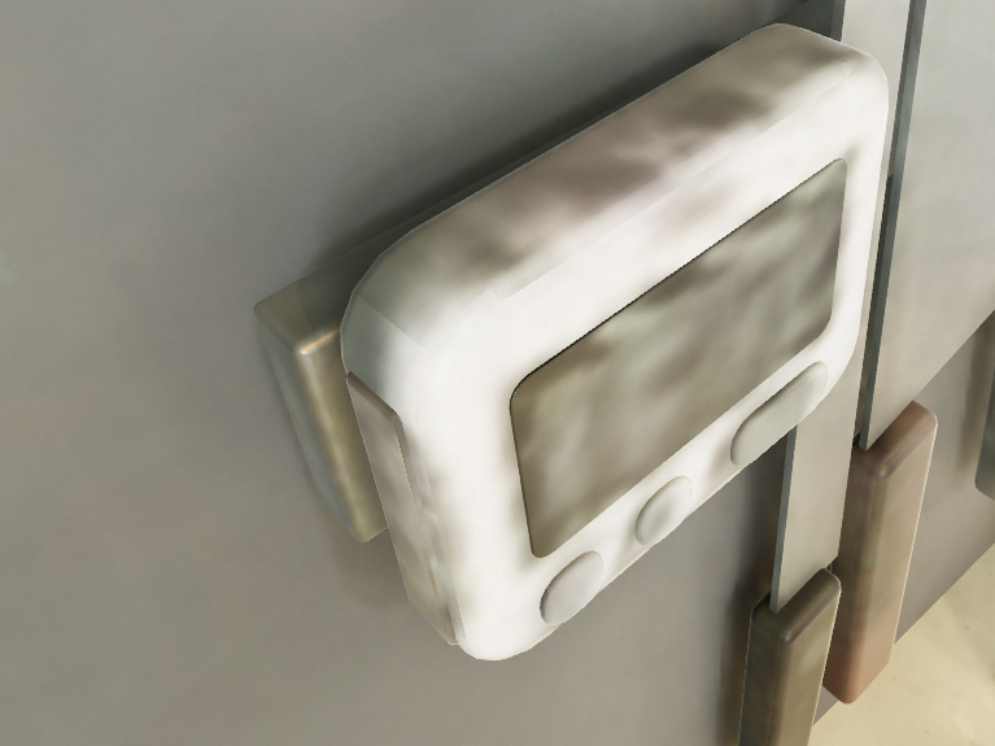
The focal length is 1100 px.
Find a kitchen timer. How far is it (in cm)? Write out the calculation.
Pixel: (581, 426)
Edge pixels: (385, 513), (887, 83)
Size in the image = √((887 - 385)² + (513 - 83)²) = 661 px
Actual size ≈ 8.4 cm
Distance = focal length × actual size / size in the image = 1100 × 8.4 / 661 = 14.0 cm
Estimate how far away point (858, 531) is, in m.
0.263
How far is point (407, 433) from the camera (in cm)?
11.6
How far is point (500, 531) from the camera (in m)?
0.131
